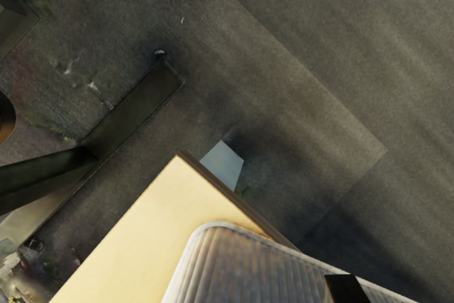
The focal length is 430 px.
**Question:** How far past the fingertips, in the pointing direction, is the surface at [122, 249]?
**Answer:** The along-axis distance from the fingertips to the surface at [122, 249] works out to 189 mm.

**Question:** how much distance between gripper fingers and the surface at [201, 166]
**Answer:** The distance from the fingertips to the surface at [201, 166] is 230 mm.

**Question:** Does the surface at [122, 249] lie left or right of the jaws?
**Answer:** To bring the tool in line with the surface at [122, 249], nudge it left.

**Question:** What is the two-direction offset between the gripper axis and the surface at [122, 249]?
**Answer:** In the gripper's frame, pointing the fingers straight at the surface at [122, 249] calls for a shift of 143 mm to the left and 44 mm down.

